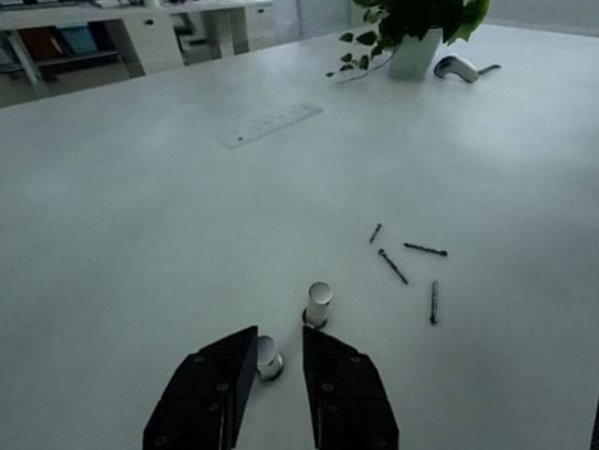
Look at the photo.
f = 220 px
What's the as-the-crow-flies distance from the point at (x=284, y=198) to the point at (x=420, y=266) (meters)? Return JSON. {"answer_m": 0.215}
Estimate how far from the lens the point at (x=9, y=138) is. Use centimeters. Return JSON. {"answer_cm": 47.3}
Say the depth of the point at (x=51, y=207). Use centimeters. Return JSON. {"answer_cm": 33.7}
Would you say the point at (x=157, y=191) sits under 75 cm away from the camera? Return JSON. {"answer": true}
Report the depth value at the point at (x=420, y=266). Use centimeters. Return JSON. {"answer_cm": 29.0}
